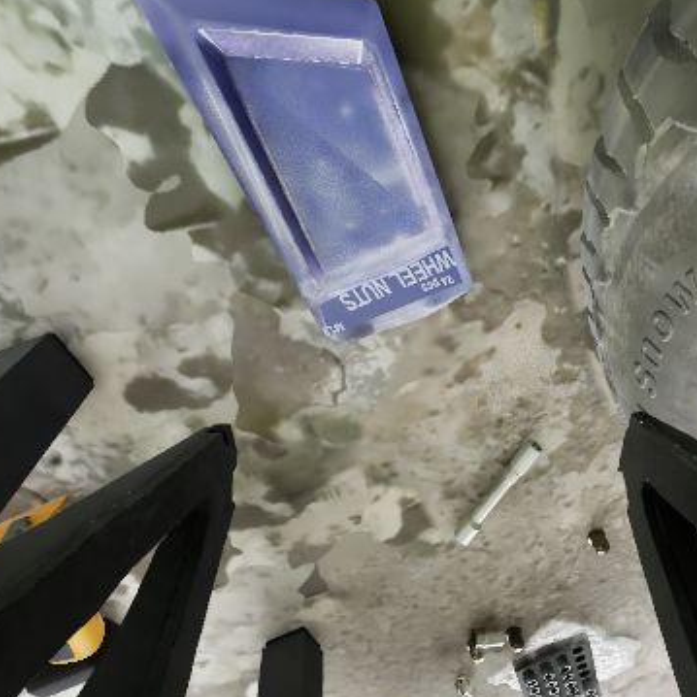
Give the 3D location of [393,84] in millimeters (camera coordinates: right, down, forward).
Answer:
(38, -187, 305)

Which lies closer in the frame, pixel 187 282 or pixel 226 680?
pixel 187 282

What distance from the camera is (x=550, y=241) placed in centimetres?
39.0

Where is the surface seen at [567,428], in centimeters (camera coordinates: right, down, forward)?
(26.5, 8.6, 50.6)

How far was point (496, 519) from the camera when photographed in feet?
1.89

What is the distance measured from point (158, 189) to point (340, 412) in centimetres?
25.1

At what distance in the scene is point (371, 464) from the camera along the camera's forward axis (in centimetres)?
51.9

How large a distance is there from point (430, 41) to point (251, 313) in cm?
25.9

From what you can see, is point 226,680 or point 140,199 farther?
point 226,680

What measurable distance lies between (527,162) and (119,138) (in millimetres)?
305

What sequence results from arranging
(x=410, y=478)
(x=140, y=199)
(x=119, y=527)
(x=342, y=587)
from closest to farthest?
(x=119, y=527)
(x=140, y=199)
(x=410, y=478)
(x=342, y=587)

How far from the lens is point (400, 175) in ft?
1.15

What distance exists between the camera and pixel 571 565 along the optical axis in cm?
63.6

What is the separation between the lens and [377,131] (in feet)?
1.10

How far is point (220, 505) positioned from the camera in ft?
0.34

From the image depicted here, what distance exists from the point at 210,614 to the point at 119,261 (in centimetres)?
43.6

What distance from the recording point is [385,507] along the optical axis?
1.816 feet
